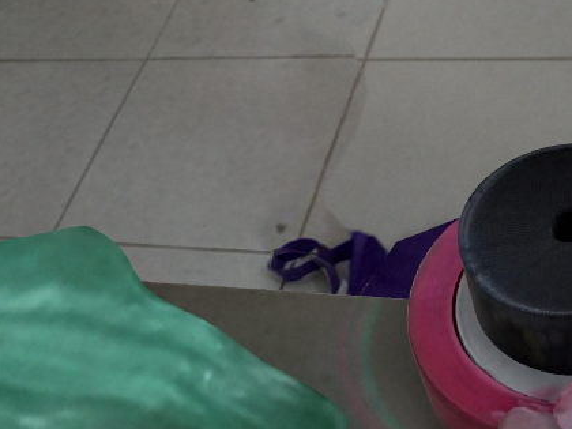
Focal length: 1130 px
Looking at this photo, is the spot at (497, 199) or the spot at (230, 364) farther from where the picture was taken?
spot at (497, 199)
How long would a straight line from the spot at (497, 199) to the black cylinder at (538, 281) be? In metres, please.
0.03
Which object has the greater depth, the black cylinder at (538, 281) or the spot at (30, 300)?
black cylinder at (538, 281)
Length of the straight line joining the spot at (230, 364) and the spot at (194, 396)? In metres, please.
0.01
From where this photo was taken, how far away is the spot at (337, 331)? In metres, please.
0.31
